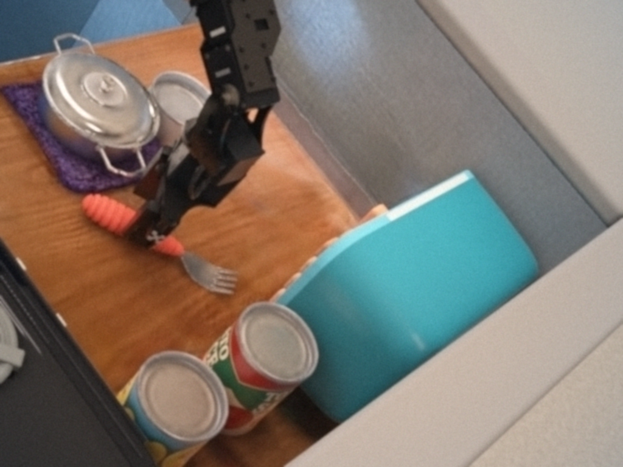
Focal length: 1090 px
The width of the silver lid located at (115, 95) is 9.5 centimetres.
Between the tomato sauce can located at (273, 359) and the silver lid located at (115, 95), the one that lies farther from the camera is the silver lid.
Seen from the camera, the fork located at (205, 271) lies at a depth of 89.9 centimetres.
